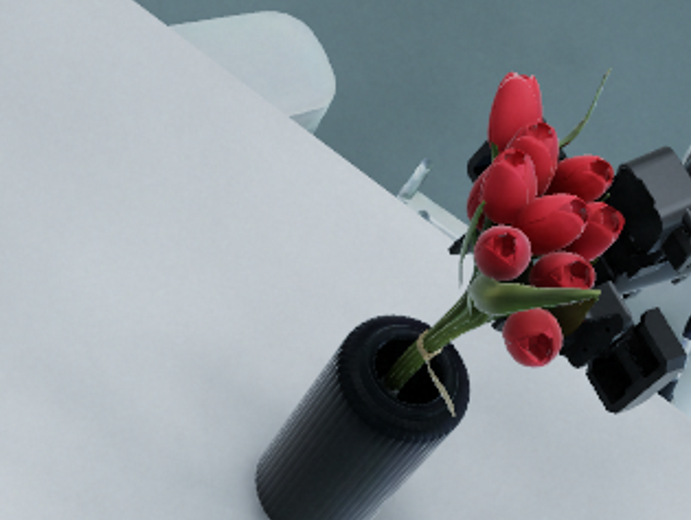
Question: How far away does the red flowers at (x=510, y=240) sit from the point where this was shot? Use metres.
Answer: 0.91 m

Question: Can you estimate how far the red flowers at (x=510, y=240) is from pixel (x=88, y=389)? Use metres.
Answer: 0.46 m

Question: Which one is closer up, pixel (x=174, y=242) or pixel (x=472, y=170)?
Answer: pixel (x=472, y=170)

Question: How much farther than pixel (x=578, y=411) is pixel (x=624, y=3) from the camera? Use metres.
Answer: 1.37 m

Question: Straight-line distance, pixel (x=187, y=472) to pixel (x=624, y=3)? Use metres.
Answer: 1.71 m

Question: Checking: how far is pixel (x=569, y=424) from my camera right now? Use metres.
Answer: 1.40 m

